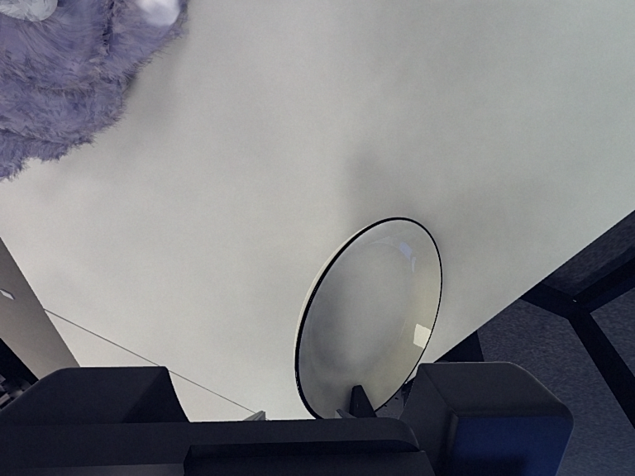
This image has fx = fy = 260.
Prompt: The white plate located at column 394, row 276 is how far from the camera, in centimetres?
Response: 25.8

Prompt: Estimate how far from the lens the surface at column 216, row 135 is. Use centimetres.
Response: 25.7

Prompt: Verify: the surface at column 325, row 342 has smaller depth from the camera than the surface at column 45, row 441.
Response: no

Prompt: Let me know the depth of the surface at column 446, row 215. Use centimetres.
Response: 23.4

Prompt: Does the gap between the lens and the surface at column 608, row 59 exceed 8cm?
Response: yes

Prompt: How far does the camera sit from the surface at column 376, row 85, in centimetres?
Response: 19.5

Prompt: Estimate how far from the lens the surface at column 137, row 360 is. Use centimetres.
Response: 68.7

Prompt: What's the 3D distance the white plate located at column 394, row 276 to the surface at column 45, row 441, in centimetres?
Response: 25.2

